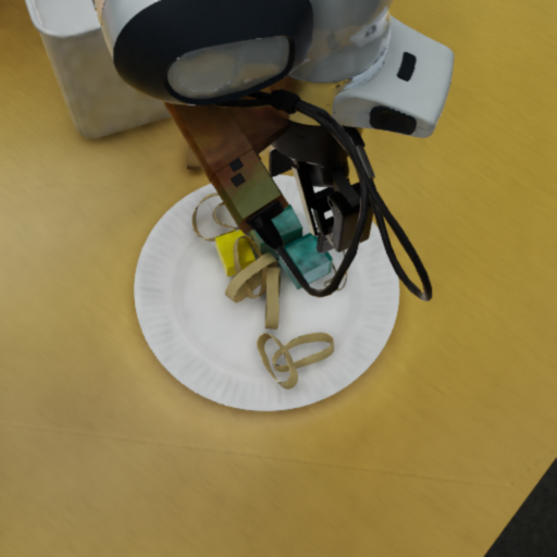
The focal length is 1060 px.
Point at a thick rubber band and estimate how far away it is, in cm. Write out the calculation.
Position in the image: (236, 297)
Edge pixels: (229, 298), (272, 255)
Size in pixels = √((272 − 229)² + (298 − 255)²) = 61 px
Actual size ≈ 5.3 cm
Distance = focal length × actual size ÷ size in pixels = 1060 × 5.3 ÷ 61 = 92.1 cm
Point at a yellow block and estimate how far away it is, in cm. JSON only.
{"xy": [225, 246], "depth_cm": 91.1}
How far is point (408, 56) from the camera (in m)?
0.676
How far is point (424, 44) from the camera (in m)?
0.687
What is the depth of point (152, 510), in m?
0.825
